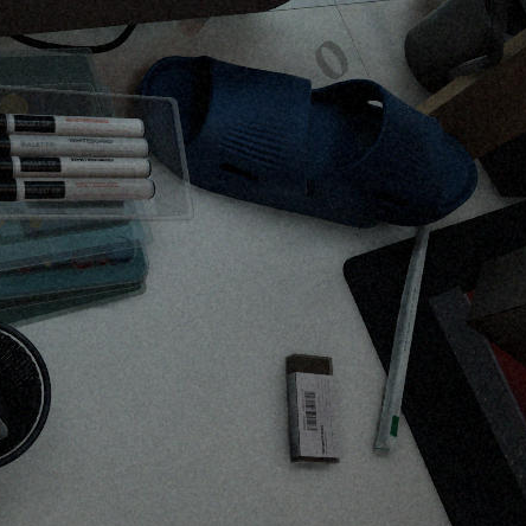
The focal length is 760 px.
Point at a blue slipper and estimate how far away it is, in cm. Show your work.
Location: (244, 133)
Edge pixels: (247, 201), (278, 72)
Apparent span = sqrt((278 - 247)**2 + (201 - 72)**2) = 133 px
Real span ~ 11.7 cm
Depth = focal length * real span / apparent span = 760 * 11.7 / 133 = 66.9 cm
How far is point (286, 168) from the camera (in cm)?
65.2
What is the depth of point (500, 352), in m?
0.752
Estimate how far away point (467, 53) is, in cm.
78.7
